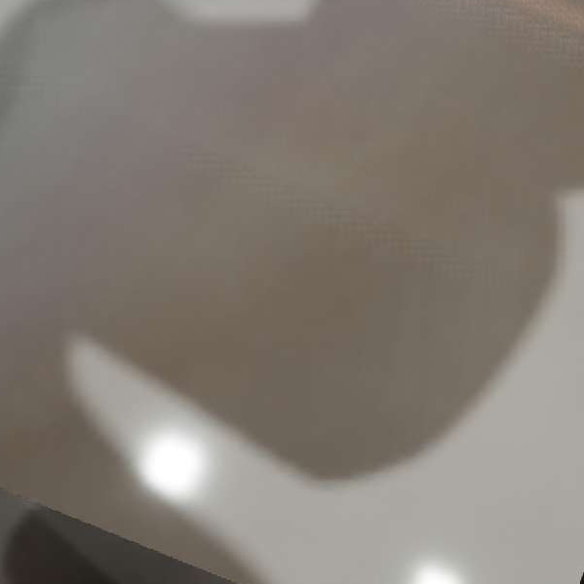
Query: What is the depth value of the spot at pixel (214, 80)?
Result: 0.34 m
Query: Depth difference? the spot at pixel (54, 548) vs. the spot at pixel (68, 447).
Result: 0.85 m
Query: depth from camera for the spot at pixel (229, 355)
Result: 0.34 m
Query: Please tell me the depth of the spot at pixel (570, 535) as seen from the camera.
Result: 0.35 m
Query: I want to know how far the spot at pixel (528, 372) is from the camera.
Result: 0.35 m
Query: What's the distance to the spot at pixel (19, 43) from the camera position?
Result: 0.34 m
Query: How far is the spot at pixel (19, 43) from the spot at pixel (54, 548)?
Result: 0.99 m
